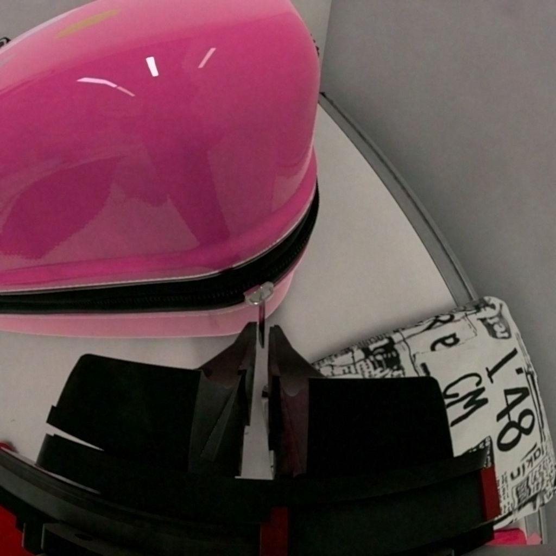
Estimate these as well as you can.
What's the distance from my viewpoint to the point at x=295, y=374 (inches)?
About 3.1 in
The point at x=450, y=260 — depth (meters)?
About 0.315 m
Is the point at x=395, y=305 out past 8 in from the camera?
Yes
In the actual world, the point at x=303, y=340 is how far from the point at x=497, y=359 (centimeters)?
About 18.7 cm
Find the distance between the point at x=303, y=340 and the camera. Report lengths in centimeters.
About 24.0 cm
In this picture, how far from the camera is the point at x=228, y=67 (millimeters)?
About 54 mm
